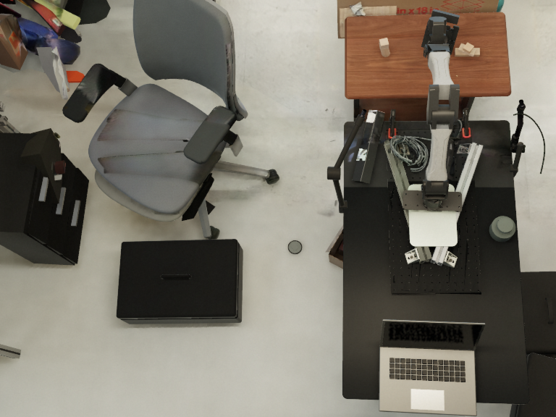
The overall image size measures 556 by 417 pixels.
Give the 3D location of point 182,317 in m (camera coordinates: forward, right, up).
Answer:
(3.060, -0.408, -0.464)

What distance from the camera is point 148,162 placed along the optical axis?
2.875 m

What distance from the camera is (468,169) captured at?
2.531m

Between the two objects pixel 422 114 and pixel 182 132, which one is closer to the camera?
pixel 182 132

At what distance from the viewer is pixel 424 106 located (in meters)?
3.390

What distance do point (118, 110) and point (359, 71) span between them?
3.288 ft

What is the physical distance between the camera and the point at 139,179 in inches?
112.45

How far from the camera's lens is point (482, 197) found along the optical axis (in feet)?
8.318

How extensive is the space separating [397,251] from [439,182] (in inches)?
11.70

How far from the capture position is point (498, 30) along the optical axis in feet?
8.845

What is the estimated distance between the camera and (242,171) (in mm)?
3294

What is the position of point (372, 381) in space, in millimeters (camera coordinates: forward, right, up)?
(2373, 312, -572)

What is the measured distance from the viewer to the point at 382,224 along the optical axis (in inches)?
99.90

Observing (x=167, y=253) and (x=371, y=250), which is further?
(x=167, y=253)

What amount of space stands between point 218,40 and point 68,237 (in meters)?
1.223

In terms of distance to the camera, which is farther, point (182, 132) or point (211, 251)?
point (211, 251)

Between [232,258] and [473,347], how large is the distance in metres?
1.157

